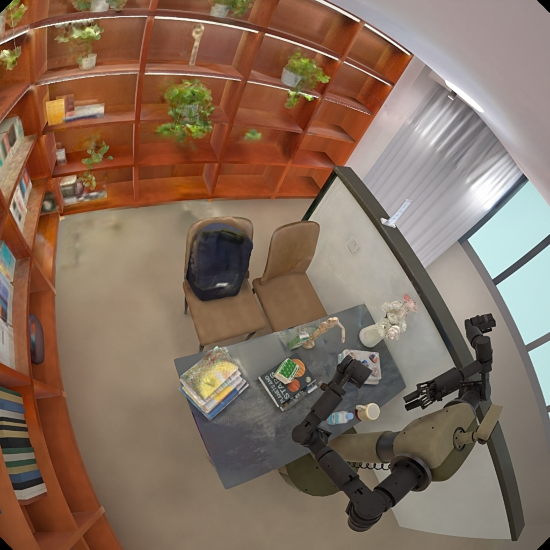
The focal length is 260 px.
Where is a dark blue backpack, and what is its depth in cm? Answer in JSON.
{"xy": [215, 275], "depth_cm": 142.0}
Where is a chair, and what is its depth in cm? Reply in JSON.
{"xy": [289, 294], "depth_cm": 181.6}
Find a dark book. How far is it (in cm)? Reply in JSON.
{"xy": [287, 391], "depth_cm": 109.4}
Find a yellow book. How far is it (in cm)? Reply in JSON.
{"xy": [212, 373], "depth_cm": 96.6}
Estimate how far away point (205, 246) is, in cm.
132.3
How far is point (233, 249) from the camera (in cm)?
140.0
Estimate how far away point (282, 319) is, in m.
1.688
